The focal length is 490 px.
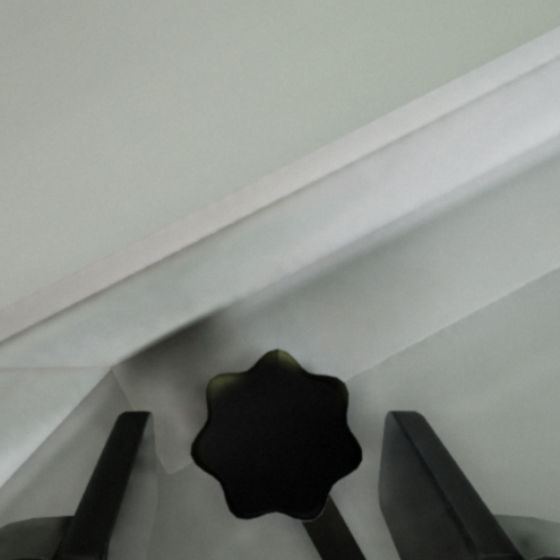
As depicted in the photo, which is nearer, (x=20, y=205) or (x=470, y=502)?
(x=470, y=502)

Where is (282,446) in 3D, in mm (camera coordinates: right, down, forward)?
(0, 31, 90)

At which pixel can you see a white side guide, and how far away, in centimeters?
(462, 223), 11.5 centimeters

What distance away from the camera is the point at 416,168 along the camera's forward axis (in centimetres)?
7.1

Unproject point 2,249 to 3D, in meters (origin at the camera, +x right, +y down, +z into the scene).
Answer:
(-0.055, -0.006, 0.092)

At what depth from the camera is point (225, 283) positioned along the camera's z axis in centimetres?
7.8

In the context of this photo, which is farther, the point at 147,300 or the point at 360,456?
the point at 360,456

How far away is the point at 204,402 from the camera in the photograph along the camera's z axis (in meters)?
0.103

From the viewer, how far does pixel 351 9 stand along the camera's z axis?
106mm

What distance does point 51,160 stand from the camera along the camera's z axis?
0.096 meters

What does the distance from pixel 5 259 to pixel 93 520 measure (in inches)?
2.22

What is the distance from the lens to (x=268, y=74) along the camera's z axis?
102 mm

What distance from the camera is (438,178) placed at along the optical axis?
0.293 ft

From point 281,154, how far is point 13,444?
75 millimetres

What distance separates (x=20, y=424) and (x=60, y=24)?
0.081 metres

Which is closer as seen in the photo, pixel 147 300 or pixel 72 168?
pixel 147 300

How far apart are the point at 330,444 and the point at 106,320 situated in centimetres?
5.1

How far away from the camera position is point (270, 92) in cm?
10.2
